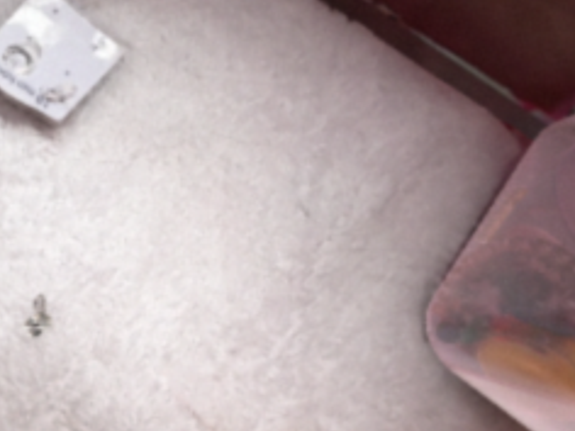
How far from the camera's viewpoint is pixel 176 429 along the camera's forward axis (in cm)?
15.3

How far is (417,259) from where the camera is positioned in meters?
0.189

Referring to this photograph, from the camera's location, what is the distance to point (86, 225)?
15.3 cm

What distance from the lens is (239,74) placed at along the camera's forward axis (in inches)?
6.95

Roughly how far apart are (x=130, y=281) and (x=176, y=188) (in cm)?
3.8

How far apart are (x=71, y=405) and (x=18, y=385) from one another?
0.020 meters

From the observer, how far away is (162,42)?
169mm

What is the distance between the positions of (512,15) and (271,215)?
12.0 centimetres

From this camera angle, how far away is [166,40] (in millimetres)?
170

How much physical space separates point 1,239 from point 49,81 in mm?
60

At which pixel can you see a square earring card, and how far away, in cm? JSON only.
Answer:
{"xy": [59, 47], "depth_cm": 14.9}

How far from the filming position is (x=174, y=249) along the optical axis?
16.2cm

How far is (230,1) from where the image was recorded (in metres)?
0.177

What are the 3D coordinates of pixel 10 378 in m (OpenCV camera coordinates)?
(-0.093, 0.056, 0.138)

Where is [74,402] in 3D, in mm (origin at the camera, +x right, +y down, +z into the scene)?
(-72, 64, 144)
